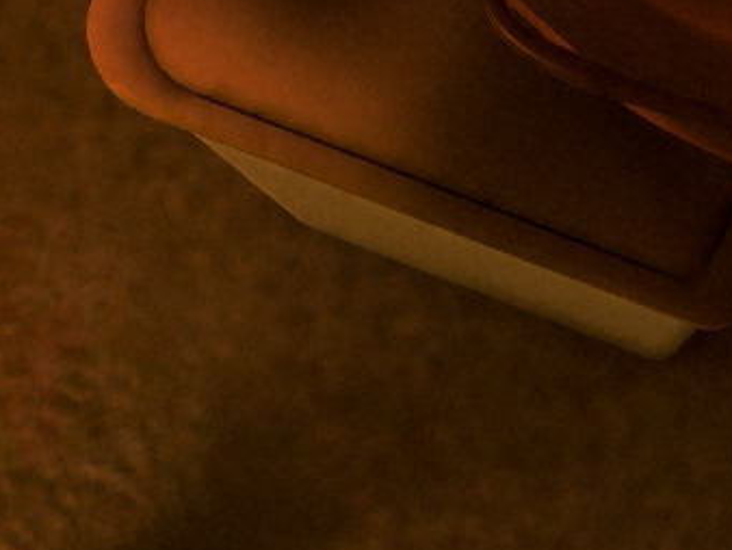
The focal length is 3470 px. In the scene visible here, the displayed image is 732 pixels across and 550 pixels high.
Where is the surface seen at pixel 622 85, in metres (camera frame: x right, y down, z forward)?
(0.057, -0.042, 0.765)

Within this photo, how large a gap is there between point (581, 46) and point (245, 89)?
0.603 ft

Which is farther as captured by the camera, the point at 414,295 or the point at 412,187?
the point at 414,295

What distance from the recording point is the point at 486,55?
1.025m

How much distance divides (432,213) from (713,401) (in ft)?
0.878

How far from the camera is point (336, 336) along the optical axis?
1281mm

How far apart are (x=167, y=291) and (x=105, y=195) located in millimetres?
44

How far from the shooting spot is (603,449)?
126.6cm

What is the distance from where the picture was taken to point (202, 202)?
129.3 centimetres

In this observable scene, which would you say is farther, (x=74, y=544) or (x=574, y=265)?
(x=74, y=544)

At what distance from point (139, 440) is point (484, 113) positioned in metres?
0.302

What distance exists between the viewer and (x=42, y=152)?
1.301m

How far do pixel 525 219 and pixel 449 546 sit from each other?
26.5cm

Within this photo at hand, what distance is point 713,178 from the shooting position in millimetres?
1019

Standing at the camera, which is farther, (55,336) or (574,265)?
(55,336)

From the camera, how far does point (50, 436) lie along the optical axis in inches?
50.51

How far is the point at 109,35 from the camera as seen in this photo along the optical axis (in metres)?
1.045

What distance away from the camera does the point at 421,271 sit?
128.2 cm

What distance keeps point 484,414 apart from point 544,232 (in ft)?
0.838

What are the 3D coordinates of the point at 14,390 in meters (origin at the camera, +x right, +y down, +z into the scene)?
(-0.131, 0.043, 1.287)

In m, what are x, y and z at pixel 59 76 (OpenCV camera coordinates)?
(-0.116, -0.075, 1.306)
